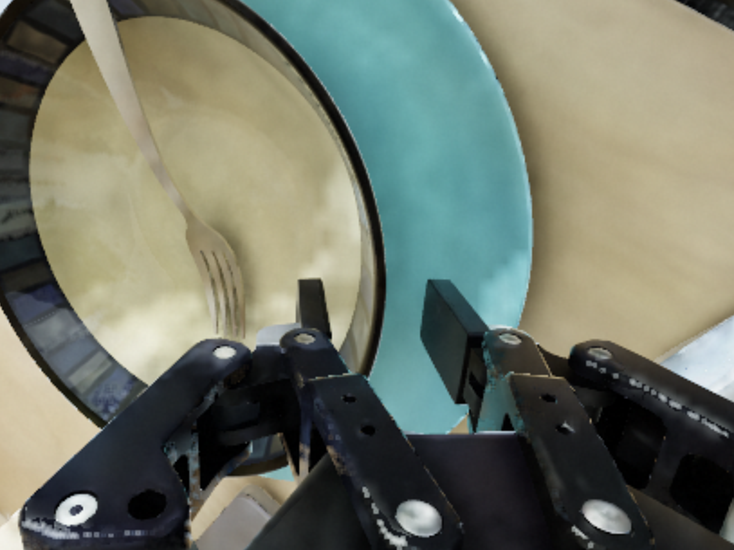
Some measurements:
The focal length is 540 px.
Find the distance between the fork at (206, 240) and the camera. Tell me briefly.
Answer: Maybe 9.1 inches.
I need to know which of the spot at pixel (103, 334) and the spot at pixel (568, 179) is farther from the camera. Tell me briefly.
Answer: the spot at pixel (103, 334)
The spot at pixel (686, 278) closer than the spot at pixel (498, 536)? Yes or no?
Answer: No.
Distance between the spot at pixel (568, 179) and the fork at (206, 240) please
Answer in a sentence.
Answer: They're about 5.7 inches apart.
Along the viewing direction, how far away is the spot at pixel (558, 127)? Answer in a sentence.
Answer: The camera is 7.8 inches from the spot at pixel (558, 127).
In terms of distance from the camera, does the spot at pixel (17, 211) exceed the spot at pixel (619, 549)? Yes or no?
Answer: Yes.
